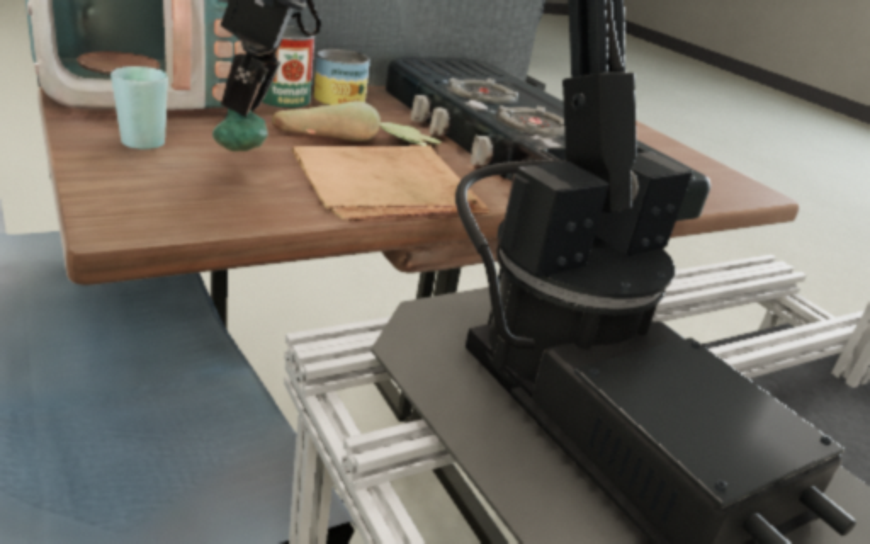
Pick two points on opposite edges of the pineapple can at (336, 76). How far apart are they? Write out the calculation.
Actual size ≈ 6.4 cm
Opposite edges: (316, 75), (367, 79)
Apparent size = sqrt((367 - 316)^2 + (79 - 75)^2) = 51 px
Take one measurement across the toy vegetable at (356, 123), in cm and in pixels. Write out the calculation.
Actual size ≈ 4.2 cm
Opposite edges: (355, 140), (358, 102)
Apparent size = sqrt((358 - 355)^2 + (140 - 102)^2) = 38 px
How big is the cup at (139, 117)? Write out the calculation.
Actual size ≈ 8.2 cm
Opposite edges: (139, 66), (139, 149)
Apparent size = 149 - 66 = 83 px
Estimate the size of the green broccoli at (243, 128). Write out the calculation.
Actual size ≈ 4.2 cm
Opposite edges: (228, 149), (255, 113)
Apparent size = sqrt((255 - 228)^2 + (149 - 113)^2) = 45 px
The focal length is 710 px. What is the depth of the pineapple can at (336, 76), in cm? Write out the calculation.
Depth = focal length * actual size / apparent size = 710 * 6.4 / 51 = 89.1 cm
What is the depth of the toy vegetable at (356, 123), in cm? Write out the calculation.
Depth = focal length * actual size / apparent size = 710 * 4.2 / 38 = 78.5 cm
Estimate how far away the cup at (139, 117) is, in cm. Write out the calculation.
Depth = focal length * actual size / apparent size = 710 * 8.2 / 83 = 70.1 cm
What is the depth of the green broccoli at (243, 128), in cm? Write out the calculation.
Depth = focal length * actual size / apparent size = 710 * 4.2 / 45 = 66.3 cm
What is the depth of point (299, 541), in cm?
47.2
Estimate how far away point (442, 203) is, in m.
0.66
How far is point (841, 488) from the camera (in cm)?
37.3
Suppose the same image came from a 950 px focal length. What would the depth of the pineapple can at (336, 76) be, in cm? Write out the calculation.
Depth = focal length * actual size / apparent size = 950 * 6.4 / 51 = 119.2 cm
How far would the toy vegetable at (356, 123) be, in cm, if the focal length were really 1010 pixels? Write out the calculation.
Depth = focal length * actual size / apparent size = 1010 * 4.2 / 38 = 111.6 cm
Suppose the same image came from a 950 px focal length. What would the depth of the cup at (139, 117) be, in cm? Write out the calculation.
Depth = focal length * actual size / apparent size = 950 * 8.2 / 83 = 93.9 cm
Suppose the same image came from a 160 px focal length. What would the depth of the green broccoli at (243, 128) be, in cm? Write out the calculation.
Depth = focal length * actual size / apparent size = 160 * 4.2 / 45 = 14.9 cm
